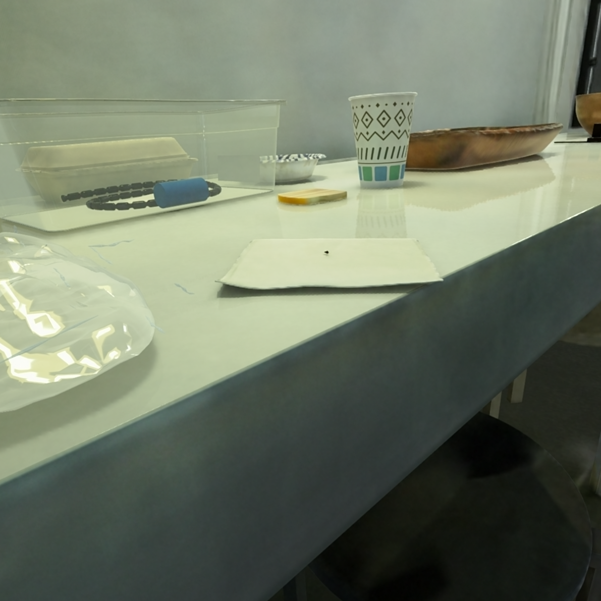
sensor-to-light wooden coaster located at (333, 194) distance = 50.6cm
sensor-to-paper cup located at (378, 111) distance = 54.9cm
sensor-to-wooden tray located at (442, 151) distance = 72.7cm
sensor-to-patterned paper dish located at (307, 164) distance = 71.0cm
